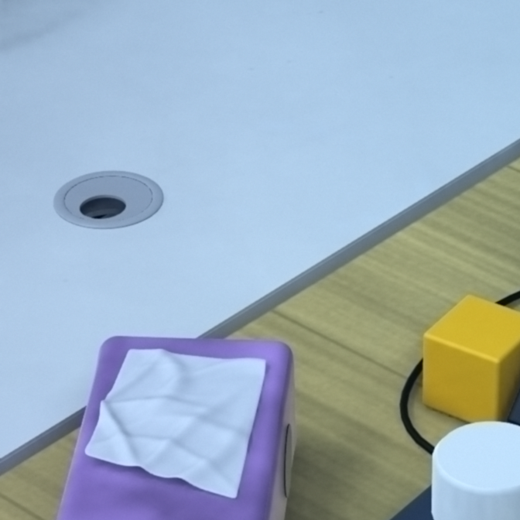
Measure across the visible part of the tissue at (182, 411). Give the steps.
Actual size ≈ 6.8 cm
Endpoints: (108, 393), (251, 429)
Size in pixels = √((251 − 108)² + (429 − 393)²) = 147 px
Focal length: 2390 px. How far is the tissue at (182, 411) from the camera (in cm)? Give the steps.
Depth = focal length × actual size / size in pixels = 2390 × 6.8 / 147 = 110.6 cm
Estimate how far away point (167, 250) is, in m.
1.287
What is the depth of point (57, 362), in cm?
120.1
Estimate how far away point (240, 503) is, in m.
1.012
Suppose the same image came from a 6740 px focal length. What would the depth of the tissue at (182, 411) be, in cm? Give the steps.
Depth = focal length × actual size / size in pixels = 6740 × 6.8 / 147 = 311.8 cm
